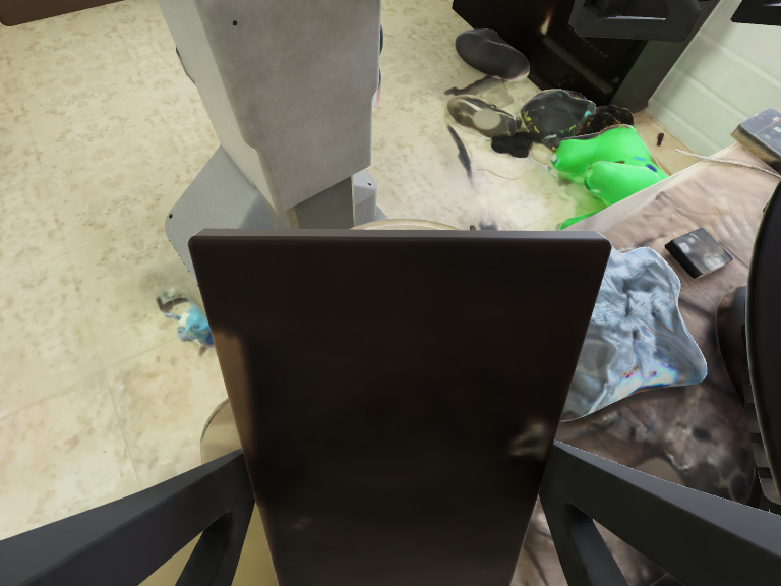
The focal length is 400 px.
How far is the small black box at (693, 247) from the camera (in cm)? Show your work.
True size ~ 4.7 cm
Edges: (682, 235), (714, 270)
Size in pixels = sqrt((714 - 682)**2 + (270 - 235)**2) = 47 px
Distance from the camera = focal length * true size / size in pixels = 400 * 4.7 / 47 = 40.0 cm
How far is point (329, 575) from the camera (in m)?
0.113
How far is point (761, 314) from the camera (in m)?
0.142
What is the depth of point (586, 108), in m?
1.472
